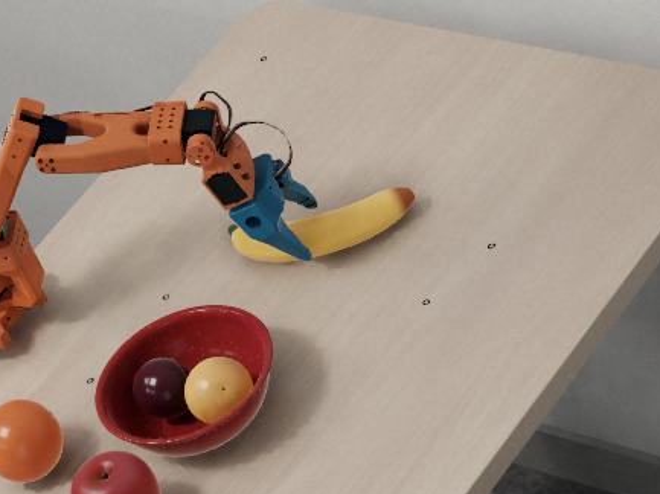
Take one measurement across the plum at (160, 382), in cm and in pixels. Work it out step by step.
Actual size ≈ 5.2 cm
Edge pixels: (159, 417), (162, 358)
Apparent size = sqrt((162 - 159)^2 + (417 - 358)^2) = 59 px
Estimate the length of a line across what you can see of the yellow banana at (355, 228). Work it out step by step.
Actual size ≈ 3.4 cm
Edge pixels: (348, 205), (360, 242)
Apparent size = sqrt((360 - 348)^2 + (242 - 205)^2) = 39 px
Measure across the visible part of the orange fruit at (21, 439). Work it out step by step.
Actual size ≈ 7.3 cm
Edge pixels: (21, 399), (21, 483)
Apparent size = 483 - 399 = 84 px
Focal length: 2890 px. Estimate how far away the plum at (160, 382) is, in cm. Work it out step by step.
Distance = focal length * actual size / apparent size = 2890 * 5.2 / 59 = 254.7 cm
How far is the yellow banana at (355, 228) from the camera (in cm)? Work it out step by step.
Distance = focal length * actual size / apparent size = 2890 * 3.4 / 39 = 251.9 cm
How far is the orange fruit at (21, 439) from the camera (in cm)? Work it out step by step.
Distance = focal length * actual size / apparent size = 2890 * 7.3 / 84 = 251.2 cm
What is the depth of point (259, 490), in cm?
243.6
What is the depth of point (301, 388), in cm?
251.0
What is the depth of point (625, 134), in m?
2.605
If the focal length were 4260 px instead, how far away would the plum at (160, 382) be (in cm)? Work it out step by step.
Distance = focal length * actual size / apparent size = 4260 * 5.2 / 59 = 375.5 cm
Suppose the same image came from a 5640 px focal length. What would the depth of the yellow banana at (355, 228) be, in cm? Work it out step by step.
Distance = focal length * actual size / apparent size = 5640 * 3.4 / 39 = 491.7 cm
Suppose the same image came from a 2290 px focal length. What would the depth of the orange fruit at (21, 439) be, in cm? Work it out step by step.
Distance = focal length * actual size / apparent size = 2290 * 7.3 / 84 = 199.0 cm
